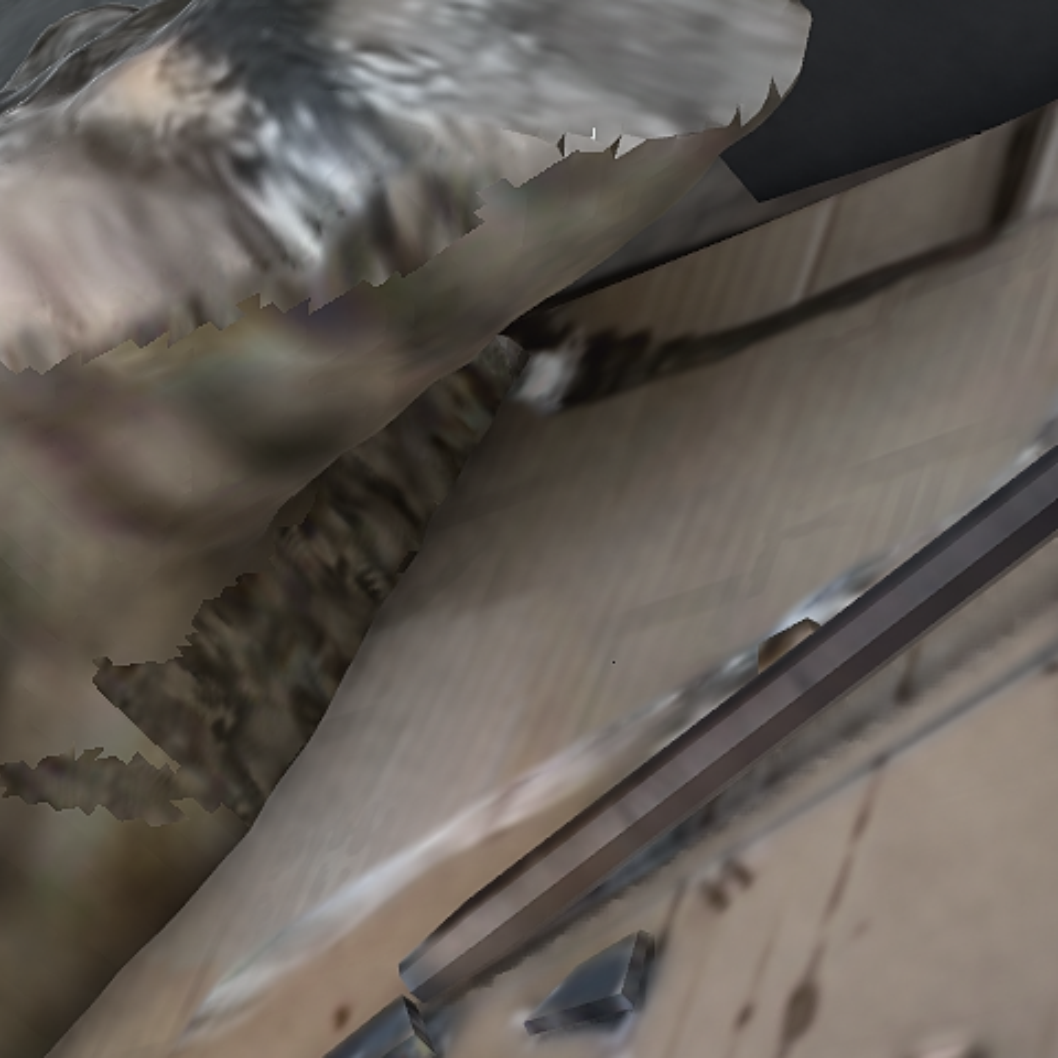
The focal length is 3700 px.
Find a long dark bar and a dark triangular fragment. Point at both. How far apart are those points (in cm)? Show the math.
Long dark bar: pixel (642, 818), depth ≈ 83.3 cm
Dark triangular fragment: pixel (624, 964), depth ≈ 81.8 cm
Difference in the image plane ≈ 3.1 cm
Depth difference = 83.3 − 81.8 = 1.5 cm
Straight-line distance = √(difference in the image plane² + depth difference²) = √(3.1² + 1.5²) = 3.4 cm
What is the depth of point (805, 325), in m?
0.97
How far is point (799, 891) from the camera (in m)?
0.80
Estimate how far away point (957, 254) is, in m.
0.94
